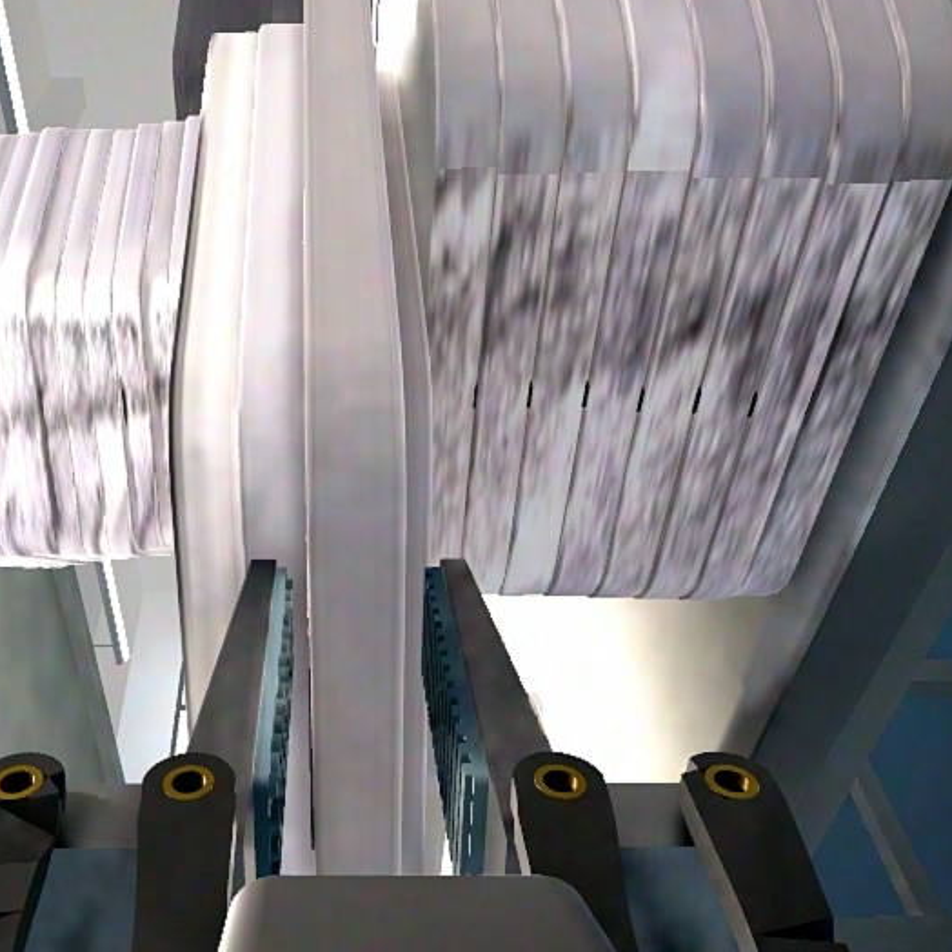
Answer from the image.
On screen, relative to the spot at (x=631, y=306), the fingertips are lower.
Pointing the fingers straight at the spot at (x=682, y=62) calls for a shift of 6cm right and 10cm up.
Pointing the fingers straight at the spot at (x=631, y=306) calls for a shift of 6cm right and 5cm up.
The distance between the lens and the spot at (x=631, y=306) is 21cm.
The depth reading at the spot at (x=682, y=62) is 19cm.
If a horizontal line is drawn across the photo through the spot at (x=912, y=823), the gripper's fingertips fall above it.
